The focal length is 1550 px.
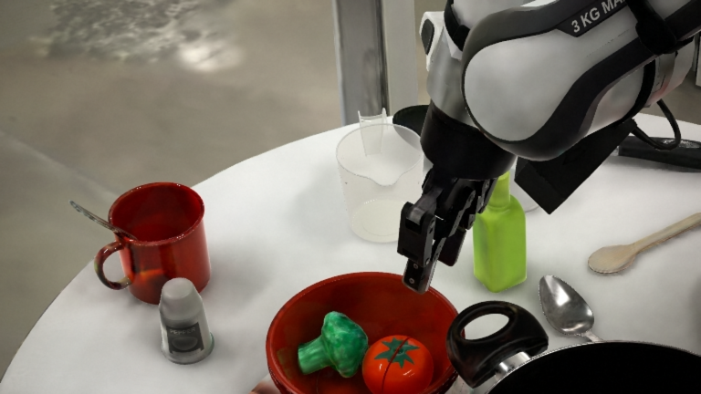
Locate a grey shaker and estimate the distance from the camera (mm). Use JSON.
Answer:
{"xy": [183, 329], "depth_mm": 1323}

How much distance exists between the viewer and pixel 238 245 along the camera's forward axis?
146.4 centimetres

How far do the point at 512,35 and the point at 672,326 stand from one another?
0.474 metres

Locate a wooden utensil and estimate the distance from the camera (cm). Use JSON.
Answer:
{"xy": [603, 258], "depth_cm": 141.4}

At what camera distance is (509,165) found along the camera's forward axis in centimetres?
116.7

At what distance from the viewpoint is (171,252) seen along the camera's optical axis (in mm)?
1364

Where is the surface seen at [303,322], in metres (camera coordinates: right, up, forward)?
(-0.040, -0.106, 1.308)

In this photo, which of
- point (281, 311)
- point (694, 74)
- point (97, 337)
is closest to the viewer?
point (281, 311)

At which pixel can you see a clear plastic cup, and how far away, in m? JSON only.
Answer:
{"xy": [382, 186], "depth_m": 1.387}

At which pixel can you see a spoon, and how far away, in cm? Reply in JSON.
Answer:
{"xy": [559, 299], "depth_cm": 136.6}

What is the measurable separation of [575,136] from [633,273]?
1.497 ft

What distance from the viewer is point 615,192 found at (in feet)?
4.885

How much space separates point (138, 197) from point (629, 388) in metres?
0.485

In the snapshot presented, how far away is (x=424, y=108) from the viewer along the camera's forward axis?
5.085 feet

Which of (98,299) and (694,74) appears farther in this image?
(694,74)

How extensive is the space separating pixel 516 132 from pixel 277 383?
36.4 centimetres

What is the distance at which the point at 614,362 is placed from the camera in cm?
119.9

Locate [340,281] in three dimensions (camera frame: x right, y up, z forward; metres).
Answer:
(-0.008, -0.072, 1.317)

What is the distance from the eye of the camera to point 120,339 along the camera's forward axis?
1.375 metres

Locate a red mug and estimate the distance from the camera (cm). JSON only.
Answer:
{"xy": [158, 221], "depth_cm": 144.2}

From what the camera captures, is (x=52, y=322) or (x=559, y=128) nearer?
(x=559, y=128)

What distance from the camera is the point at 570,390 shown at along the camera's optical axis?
1.213 m
